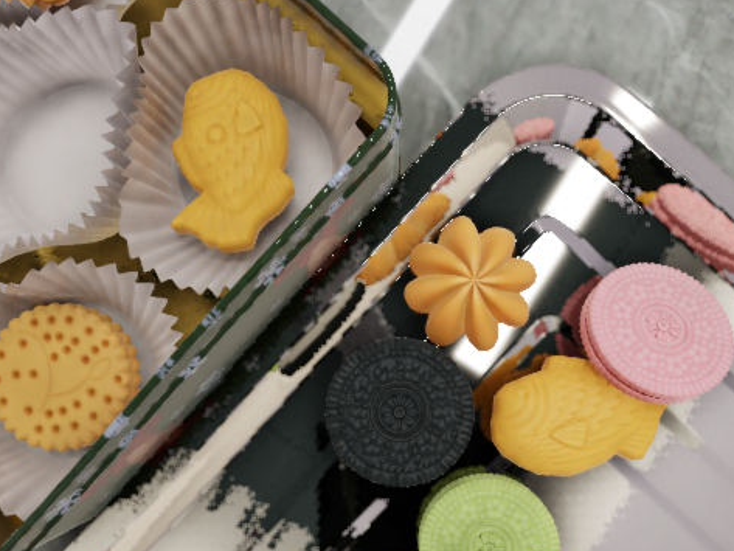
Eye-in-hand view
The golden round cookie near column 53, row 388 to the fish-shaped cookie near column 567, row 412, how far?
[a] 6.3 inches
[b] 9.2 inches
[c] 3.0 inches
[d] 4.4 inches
a

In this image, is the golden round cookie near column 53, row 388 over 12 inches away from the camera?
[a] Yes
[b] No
b

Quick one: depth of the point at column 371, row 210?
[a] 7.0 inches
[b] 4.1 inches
a

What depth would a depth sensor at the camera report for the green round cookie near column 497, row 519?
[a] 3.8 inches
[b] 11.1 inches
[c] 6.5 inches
c

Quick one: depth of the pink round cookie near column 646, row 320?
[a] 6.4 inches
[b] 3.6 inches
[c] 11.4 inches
a

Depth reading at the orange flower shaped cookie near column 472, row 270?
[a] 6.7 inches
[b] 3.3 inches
a

